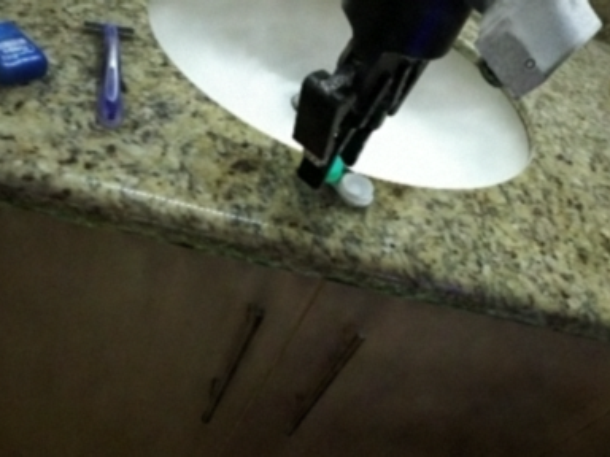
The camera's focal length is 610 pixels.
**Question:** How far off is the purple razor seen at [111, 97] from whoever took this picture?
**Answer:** roughly 44.9 cm

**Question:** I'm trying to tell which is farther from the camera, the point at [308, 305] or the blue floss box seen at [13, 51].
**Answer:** the point at [308, 305]

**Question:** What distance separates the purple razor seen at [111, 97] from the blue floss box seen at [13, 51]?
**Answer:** roughly 7.2 cm

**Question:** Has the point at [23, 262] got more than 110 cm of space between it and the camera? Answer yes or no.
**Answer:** no

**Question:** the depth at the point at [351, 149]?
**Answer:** roughly 47.8 cm

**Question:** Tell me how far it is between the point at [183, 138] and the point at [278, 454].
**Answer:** roughly 47.1 cm

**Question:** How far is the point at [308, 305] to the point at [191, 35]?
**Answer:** roughly 37.3 cm

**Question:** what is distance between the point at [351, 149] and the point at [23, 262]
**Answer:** roughly 27.9 cm

